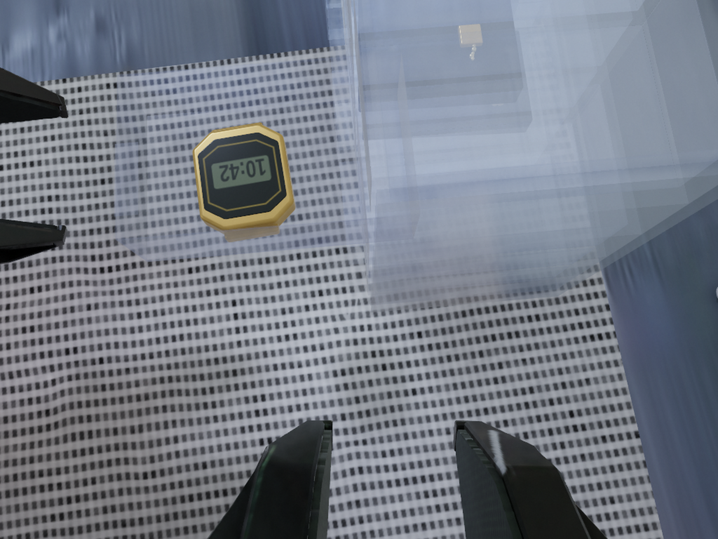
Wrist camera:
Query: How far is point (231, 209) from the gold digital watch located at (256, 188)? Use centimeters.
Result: 1.1 cm
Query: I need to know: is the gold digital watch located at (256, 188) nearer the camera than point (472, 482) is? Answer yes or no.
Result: no
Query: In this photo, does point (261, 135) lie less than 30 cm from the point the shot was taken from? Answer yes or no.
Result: yes
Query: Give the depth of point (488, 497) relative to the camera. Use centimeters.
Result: 7.8 cm
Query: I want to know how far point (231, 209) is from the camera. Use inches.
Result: 7.6 in
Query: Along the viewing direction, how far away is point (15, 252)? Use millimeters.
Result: 184 mm
